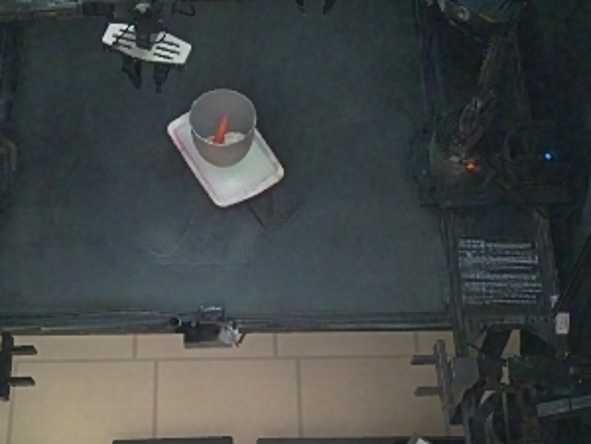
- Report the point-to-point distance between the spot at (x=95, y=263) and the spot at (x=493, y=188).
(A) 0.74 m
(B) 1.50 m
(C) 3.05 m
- A
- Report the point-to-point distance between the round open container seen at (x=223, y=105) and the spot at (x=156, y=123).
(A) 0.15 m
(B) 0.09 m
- A
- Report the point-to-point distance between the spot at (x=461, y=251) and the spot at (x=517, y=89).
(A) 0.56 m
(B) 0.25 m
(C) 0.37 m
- C
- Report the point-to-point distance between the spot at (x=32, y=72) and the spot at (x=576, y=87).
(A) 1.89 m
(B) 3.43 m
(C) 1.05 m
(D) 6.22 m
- C
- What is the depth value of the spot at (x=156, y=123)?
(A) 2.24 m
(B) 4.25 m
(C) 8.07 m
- A
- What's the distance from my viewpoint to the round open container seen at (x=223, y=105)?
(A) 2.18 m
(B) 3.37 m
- A
